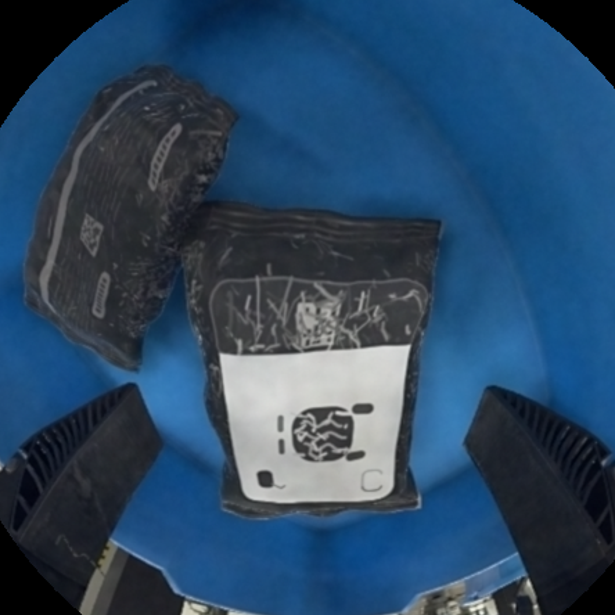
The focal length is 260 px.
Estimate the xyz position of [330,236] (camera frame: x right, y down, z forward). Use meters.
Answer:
(0.006, -0.020, 0.071)

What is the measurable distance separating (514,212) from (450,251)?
0.093 feet

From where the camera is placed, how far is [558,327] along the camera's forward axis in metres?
0.071

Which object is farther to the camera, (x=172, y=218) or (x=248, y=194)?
(x=248, y=194)

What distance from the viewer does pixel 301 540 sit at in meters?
0.129

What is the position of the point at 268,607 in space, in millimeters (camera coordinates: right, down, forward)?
(-28, 175, 76)

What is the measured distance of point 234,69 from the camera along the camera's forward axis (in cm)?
6.4

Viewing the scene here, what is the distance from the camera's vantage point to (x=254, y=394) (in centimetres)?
7.4

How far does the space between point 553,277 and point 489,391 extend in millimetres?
50

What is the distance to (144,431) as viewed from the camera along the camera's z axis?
6.5 cm

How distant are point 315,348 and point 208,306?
0.032 metres

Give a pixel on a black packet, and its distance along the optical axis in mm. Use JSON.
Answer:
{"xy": [263, 279], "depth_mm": 68}

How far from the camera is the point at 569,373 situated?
0.074 meters

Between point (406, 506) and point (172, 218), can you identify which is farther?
point (406, 506)

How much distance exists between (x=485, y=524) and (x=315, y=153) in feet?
0.635

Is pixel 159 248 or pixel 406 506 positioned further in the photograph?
pixel 406 506

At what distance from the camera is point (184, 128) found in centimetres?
5.0

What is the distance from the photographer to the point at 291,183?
78 mm
